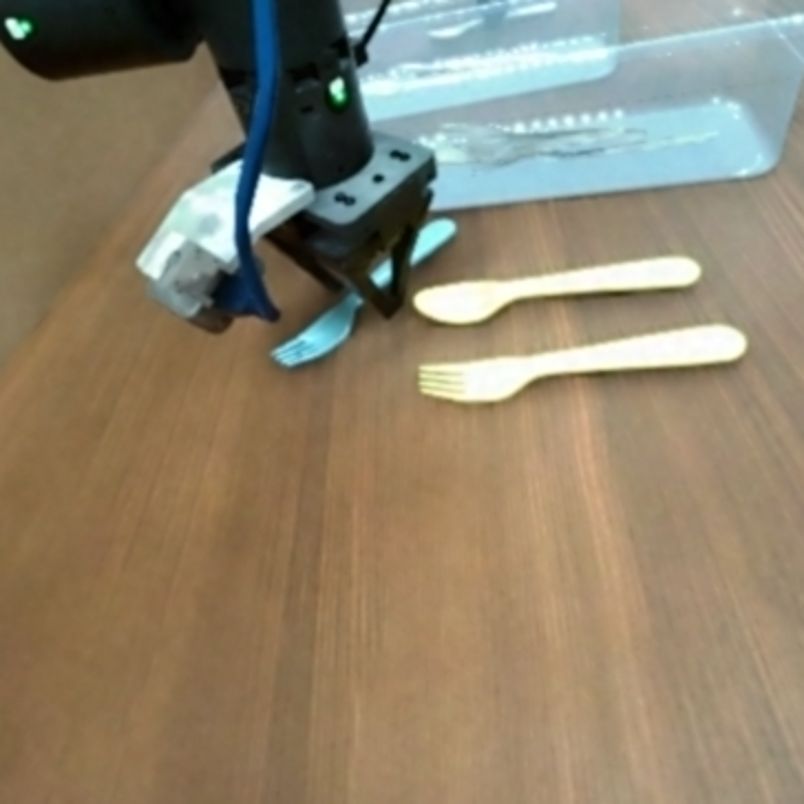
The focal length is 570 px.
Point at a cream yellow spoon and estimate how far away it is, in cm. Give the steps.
Position in the image: (663, 274)
Endpoints: (417, 308), (697, 274)
Size in pixels = √((697 − 417)² + (308 − 274)²) = 282 px
Actual size ≈ 15.5 cm
Depth = focal length × actual size / size in pixels = 570 × 15.5 / 282 = 31.3 cm
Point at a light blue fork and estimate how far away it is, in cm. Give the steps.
Position in the image: (336, 332)
Endpoints: (287, 362), (357, 308)
Size in pixels = √((357 − 287)² + (362 − 308)²) = 88 px
Actual size ≈ 5.4 cm
Depth = focal length × actual size / size in pixels = 570 × 5.4 / 88 = 35.0 cm
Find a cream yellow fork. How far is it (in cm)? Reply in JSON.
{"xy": [491, 372], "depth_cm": 29.8}
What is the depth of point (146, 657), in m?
0.233
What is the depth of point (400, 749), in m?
0.192
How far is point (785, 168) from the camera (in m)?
0.374
